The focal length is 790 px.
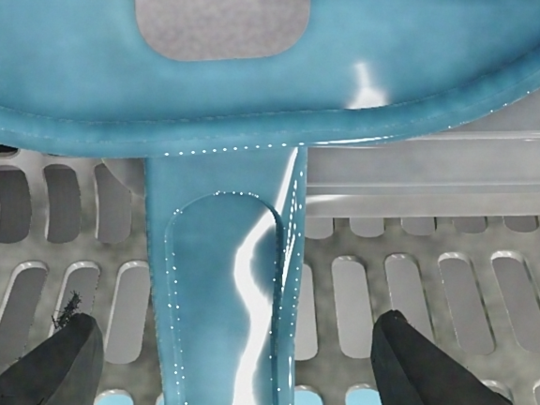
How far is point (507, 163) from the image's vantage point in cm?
13.4

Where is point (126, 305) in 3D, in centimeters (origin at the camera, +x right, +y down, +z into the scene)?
(-5.0, 3.6, 27.3)

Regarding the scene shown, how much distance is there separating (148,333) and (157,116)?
9.9 cm

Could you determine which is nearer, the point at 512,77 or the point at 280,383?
the point at 512,77

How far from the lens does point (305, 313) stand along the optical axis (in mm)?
279

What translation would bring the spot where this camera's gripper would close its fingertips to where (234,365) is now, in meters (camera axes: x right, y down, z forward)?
(-0.001, 0.012, 0.016)

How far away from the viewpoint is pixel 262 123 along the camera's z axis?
4.61 inches

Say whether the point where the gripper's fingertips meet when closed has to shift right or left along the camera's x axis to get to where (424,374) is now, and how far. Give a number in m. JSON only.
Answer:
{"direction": "right", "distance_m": 0.028}

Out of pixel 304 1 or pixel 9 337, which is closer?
pixel 304 1

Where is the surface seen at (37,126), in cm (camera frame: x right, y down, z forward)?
(-3.4, -1.1, 11.4)

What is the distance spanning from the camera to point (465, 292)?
0.902 ft

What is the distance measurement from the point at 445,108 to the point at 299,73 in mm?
22

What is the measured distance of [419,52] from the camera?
0.113m

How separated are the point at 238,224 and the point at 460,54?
0.142 feet

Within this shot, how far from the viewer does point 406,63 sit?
0.114m

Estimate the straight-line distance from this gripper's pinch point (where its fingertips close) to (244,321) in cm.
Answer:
0.9

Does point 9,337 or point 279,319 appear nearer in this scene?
point 279,319

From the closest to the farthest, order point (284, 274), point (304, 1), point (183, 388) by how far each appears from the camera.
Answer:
point (304, 1), point (284, 274), point (183, 388)

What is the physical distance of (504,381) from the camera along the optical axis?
0.193 m

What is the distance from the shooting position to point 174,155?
0.117 metres

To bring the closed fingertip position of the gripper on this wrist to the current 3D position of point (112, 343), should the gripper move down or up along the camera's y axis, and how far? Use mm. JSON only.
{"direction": "down", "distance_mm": 32}

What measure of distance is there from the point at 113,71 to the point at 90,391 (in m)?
0.053

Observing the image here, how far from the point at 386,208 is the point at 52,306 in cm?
11.0

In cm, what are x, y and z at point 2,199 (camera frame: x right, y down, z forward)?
(-8.3, -0.1, 24.2)

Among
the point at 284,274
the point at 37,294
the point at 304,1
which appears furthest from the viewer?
the point at 37,294

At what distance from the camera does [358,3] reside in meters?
0.107
